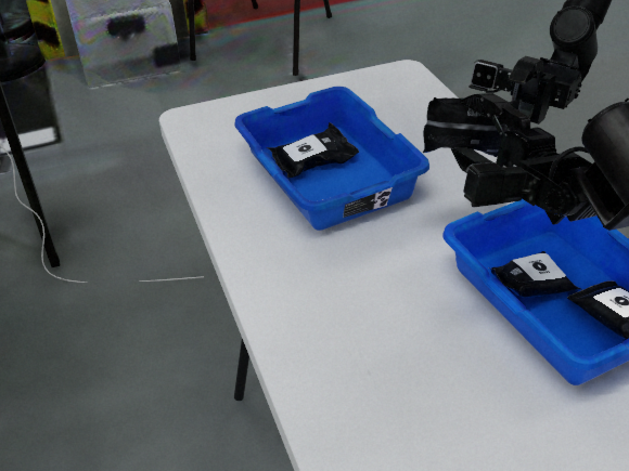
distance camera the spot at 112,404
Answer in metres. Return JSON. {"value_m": 2.02}
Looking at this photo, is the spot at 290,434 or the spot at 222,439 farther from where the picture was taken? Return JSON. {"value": "spot at 222,439"}
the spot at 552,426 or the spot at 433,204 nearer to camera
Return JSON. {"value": "spot at 552,426"}
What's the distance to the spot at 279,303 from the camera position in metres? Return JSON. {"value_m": 1.20}
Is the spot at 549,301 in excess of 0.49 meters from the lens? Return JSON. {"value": true}
